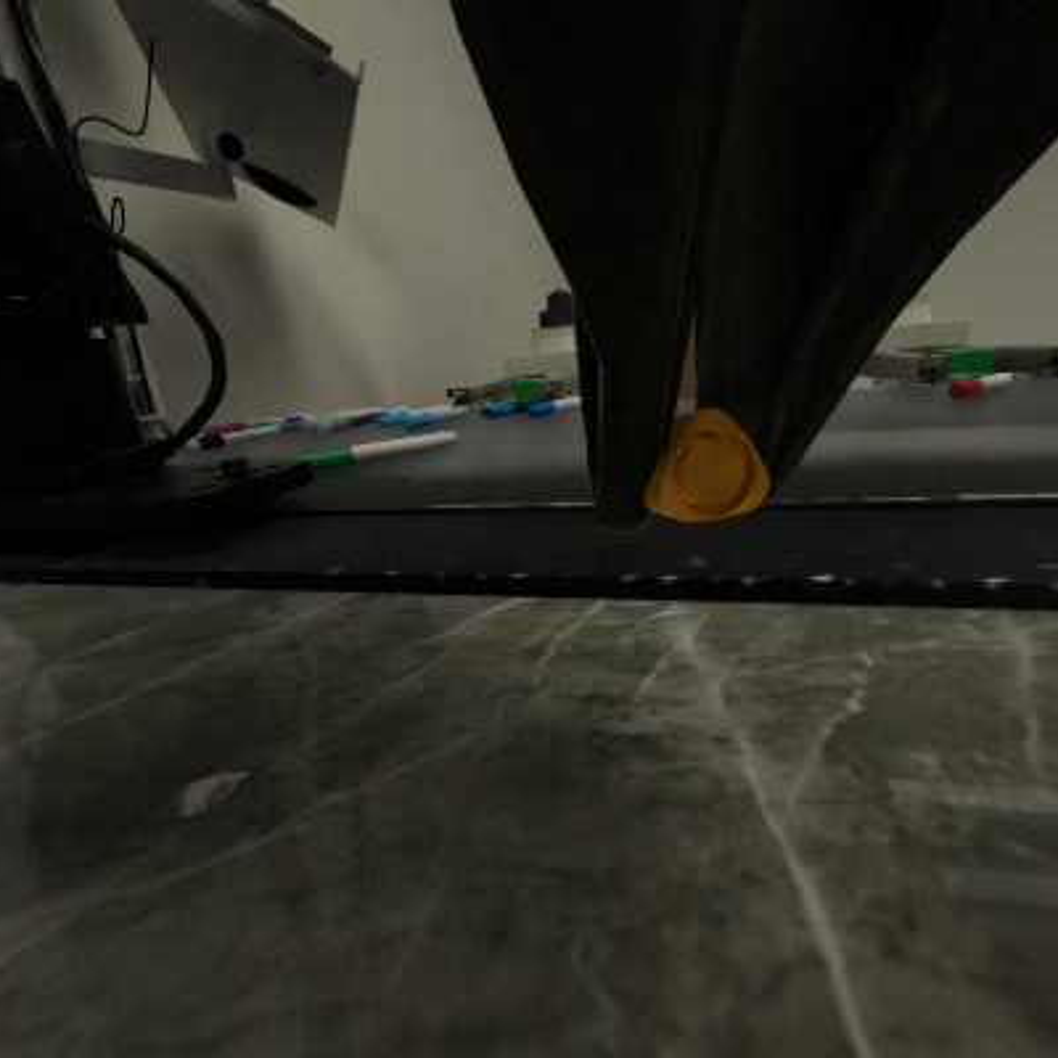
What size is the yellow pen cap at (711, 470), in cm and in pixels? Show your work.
Real span ≈ 1.2 cm
Opposite edges: (664, 451), (766, 493)
Apparent span = √((766 − 664)² + (493 − 451)²) = 110 px
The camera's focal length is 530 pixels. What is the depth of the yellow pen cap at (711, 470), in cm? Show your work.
Distance = focal length × real span / apparent span = 530 × 1.2 / 110 = 5.8 cm
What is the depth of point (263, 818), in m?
0.079
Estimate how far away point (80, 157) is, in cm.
47.9
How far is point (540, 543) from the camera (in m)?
0.174
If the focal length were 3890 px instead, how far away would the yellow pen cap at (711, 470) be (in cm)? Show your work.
Distance = focal length × real span / apparent span = 3890 × 1.2 / 110 = 42.4 cm
